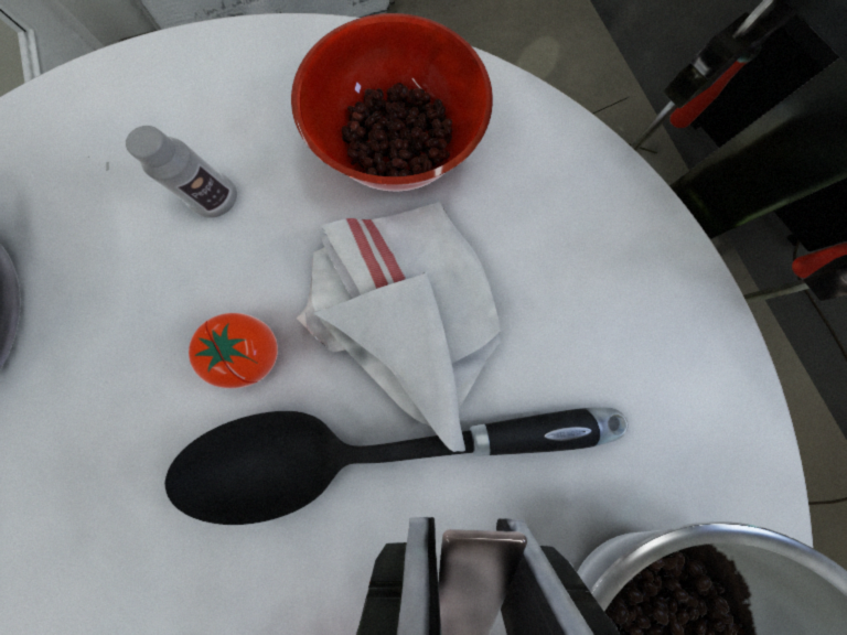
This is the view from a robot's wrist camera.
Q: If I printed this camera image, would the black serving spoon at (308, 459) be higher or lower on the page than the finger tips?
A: higher
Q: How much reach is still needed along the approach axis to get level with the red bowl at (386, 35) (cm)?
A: ~15.3 centimetres
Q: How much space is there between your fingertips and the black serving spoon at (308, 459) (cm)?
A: ~19.6 centimetres
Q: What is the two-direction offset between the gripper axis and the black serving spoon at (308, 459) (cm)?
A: 10.5 centimetres left, 4.0 centimetres down
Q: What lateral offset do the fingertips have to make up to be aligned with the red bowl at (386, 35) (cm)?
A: 4.4 centimetres left
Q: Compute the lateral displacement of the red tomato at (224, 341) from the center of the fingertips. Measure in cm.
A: 15.7 centimetres left
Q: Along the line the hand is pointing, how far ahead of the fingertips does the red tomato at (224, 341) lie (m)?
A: ~0.130 metres
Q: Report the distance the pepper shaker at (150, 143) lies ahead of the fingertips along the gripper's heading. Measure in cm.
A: ~11.4 centimetres
